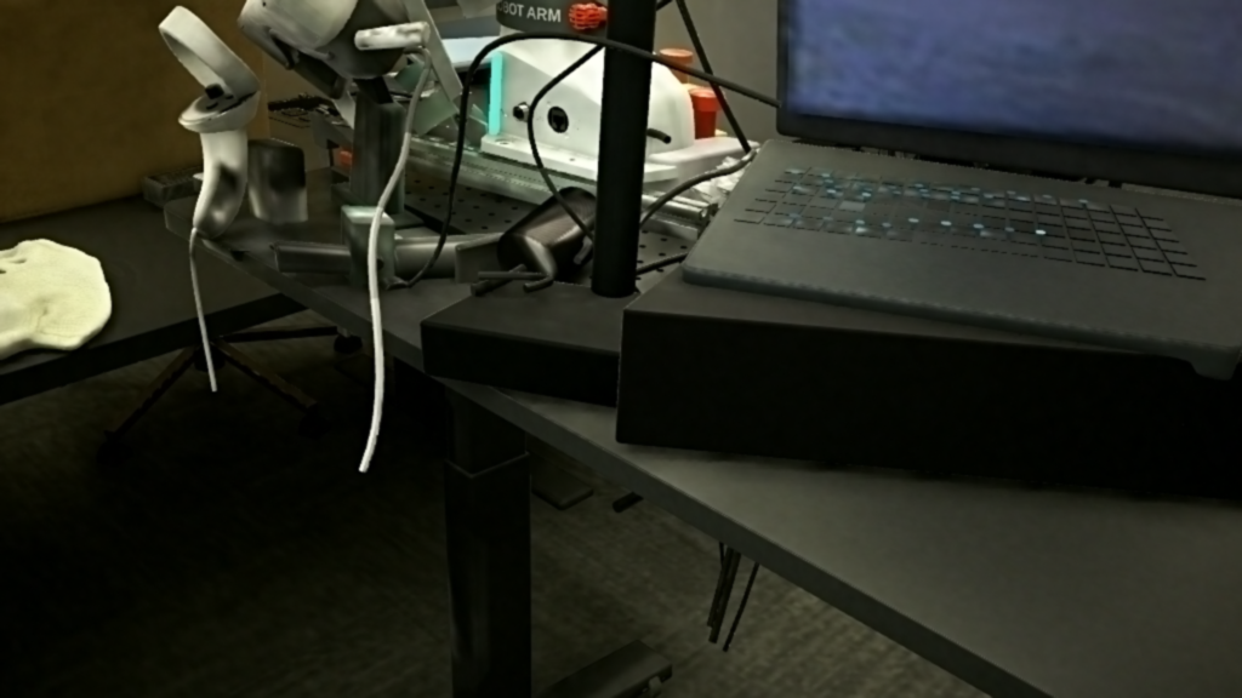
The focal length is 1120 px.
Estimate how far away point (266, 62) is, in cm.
212.9
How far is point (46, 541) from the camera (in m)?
1.933
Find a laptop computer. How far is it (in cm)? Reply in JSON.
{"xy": [986, 265], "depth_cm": 67.9}
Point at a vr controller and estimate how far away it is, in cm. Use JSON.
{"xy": [226, 79], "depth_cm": 89.5}
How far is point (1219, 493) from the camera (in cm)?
63.9
